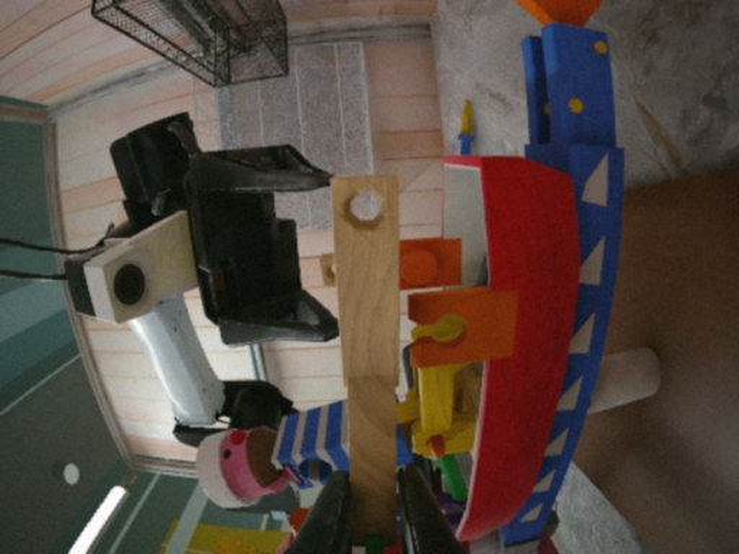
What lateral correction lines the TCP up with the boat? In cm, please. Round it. Right: 4 cm.
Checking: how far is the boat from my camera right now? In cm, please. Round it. 10 cm.
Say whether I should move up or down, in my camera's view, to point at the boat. Up.
